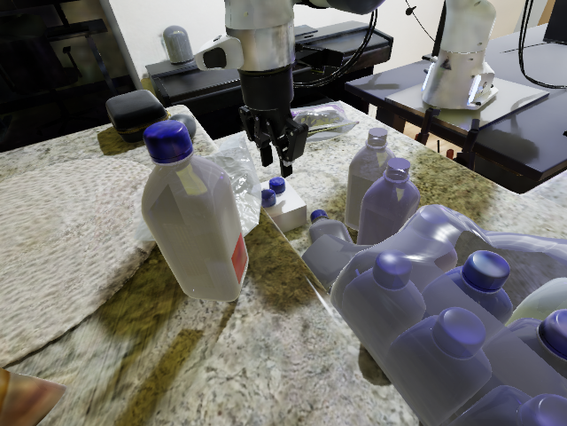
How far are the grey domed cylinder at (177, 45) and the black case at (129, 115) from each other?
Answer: The distance is about 1.193 m.
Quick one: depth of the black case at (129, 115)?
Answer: Looks like 0.545 m.
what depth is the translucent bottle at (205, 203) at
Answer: Roughly 0.221 m.
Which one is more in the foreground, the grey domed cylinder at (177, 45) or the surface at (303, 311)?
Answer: The surface at (303, 311) is closer.
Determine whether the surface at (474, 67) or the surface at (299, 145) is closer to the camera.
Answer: The surface at (299, 145), by the look of it.
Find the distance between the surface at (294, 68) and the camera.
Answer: Maybe 1.593 m.
